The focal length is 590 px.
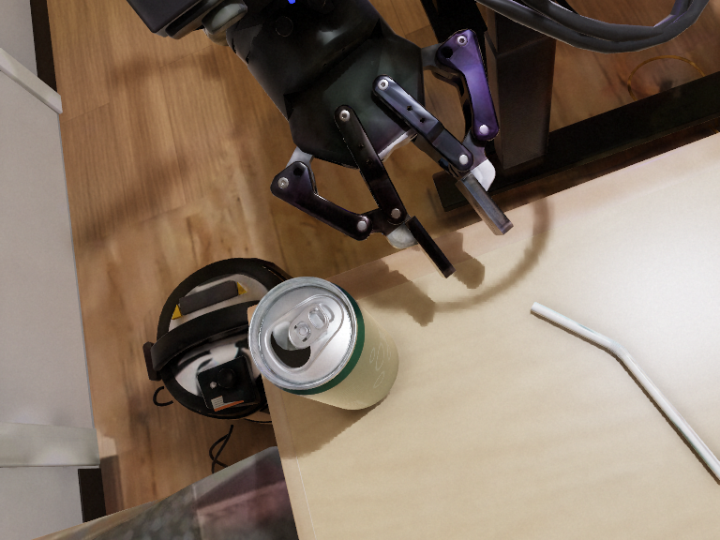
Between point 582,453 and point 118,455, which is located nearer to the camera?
point 582,453

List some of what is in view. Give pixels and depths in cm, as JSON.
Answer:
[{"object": "green can", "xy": [315, 337], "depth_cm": 27.1}, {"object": "white straw", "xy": [595, 337], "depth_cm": 33.7}]

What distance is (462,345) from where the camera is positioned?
1.181ft

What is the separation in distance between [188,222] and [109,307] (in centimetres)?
26.3

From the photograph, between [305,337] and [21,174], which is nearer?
[305,337]

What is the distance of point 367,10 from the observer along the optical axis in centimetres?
29.8

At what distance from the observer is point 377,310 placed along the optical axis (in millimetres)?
380

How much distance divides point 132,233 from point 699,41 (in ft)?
4.237

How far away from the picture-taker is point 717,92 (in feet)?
3.450

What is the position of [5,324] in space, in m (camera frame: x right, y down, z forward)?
(-0.671, 0.104, 1.111)

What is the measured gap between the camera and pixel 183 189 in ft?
4.545

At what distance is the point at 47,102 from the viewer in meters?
1.507

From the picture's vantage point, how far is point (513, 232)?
374 mm

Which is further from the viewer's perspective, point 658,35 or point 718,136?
point 718,136

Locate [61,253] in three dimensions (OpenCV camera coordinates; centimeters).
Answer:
(-68.8, -3.8, 135.4)

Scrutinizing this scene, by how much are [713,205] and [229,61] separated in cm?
133.3

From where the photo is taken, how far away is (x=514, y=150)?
3.427 feet

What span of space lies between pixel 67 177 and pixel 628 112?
4.257 feet
